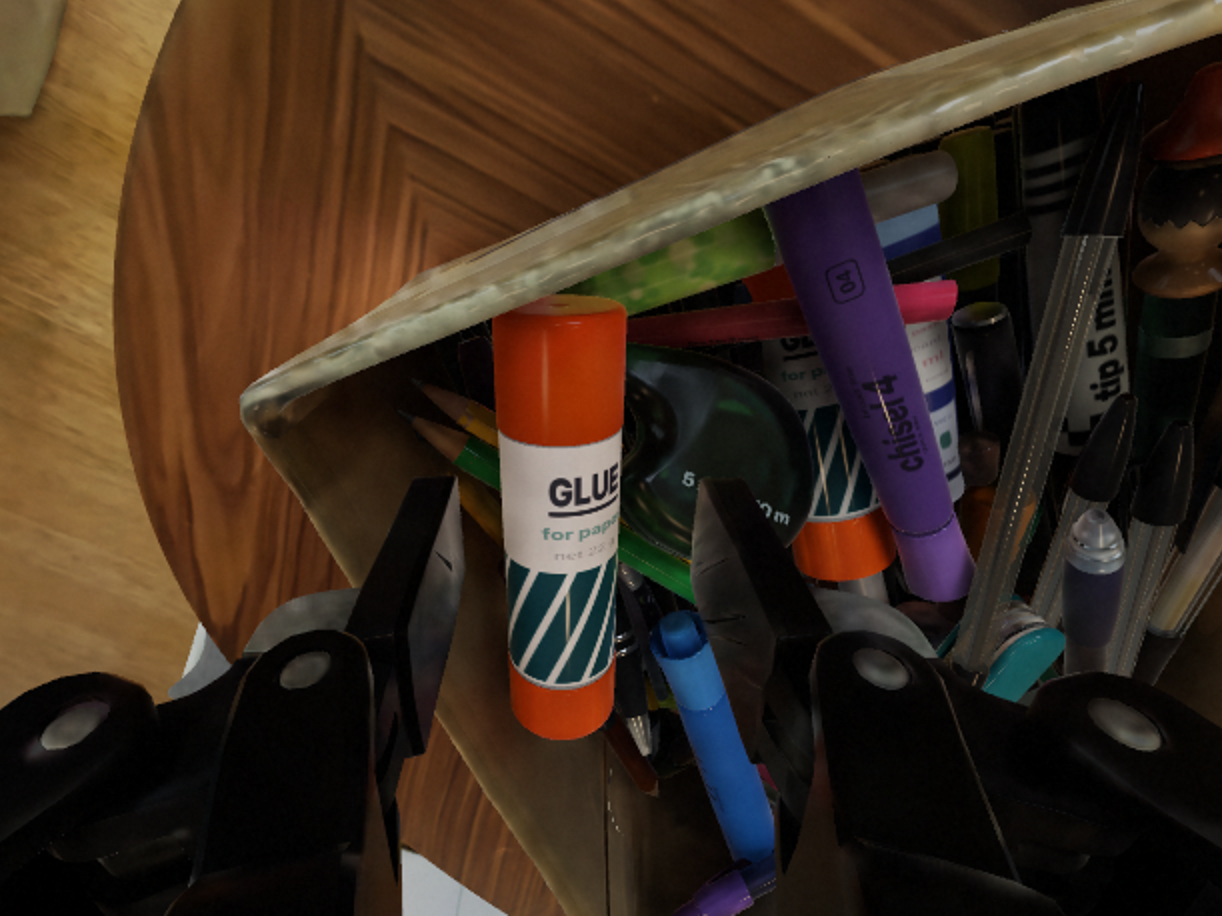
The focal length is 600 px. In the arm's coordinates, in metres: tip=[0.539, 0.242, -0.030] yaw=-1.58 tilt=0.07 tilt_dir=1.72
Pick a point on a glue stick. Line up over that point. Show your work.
Glue stick: at (557, 559)
Spot straight below the gripper: (577, 474)
Gap right in the image: about -0.004 m
Gap up in the image: about -0.020 m
Image right, in the arm's axes = (cos(yaw), sin(yaw)) = (cos(-1.58), sin(-1.58)) = (-0.009, -1.000)
Image up, in the arm's axes = (-sin(yaw), cos(yaw)) = (1.000, -0.009)
Move = gap right * image right + gap up * image up = -0.004 * (-0.009, -1.000) + (-0.020) * (1.000, -0.009) = (-0.020, 0.004) m
Goal = tip + move = (0.539, 0.242) + (-0.020, 0.004) = (0.519, 0.246) m
Length of the move = sqrt((-0.020)^2 + 0.004^2) = 0.02040 m
Lined up before the move (within 0.02 m)? 0.02040 >= 0.02, so no
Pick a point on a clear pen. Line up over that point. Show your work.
Clear pen: at (989, 603)
Spot straight below the gripper: (577, 474)
Gap right in the image: about 0.102 m
Gap up in the image: about -0.044 m
Image right, in the arm's axes = (cos(yaw), sin(yaw)) = (cos(-1.58), sin(-1.58)) = (-0.009, -1.000)
Image up, in the arm's axes = (-sin(yaw), cos(yaw)) = (1.000, -0.009)
Move = gap right * image right + gap up * image up = 0.102 * (-0.009, -1.000) + (-0.044) * (1.000, -0.009) = (-0.045, -0.102) m
Goal = tip + move = (0.539, 0.242) + (-0.045, -0.102) = (0.494, 0.140) m
Length of the move = sqrt((-0.045)^2 + (-0.102)^2) = 0.111 m
Lined up before the move (within 0.02 m)? 0.111 >= 0.02, so no
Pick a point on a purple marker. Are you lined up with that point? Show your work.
Purple marker: at (839, 301)
Spot straight below the gripper: (577, 474)
Gap right in the image: about 0.053 m
Gap up in the image: about 0.029 m
Image right, in the arm's axes = (cos(yaw), sin(yaw)) = (cos(-1.58), sin(-1.58)) = (-0.009, -1.000)
Image up, in the arm's axes = (-sin(yaw), cos(yaw)) = (1.000, -0.009)
Move = gap right * image right + gap up * image up = 0.053 * (-0.009, -1.000) + 0.029 * (1.000, -0.009) = (0.029, -0.053) m
Goal = tip + move = (0.539, 0.242) + (0.029, -0.053) = (0.568, 0.189) m
Length of the move = sqrt(0.029^2 + (-0.053)^2) = 0.060 m
Lined up (within 0.02 m)? 0.060 >= 0.02, so no
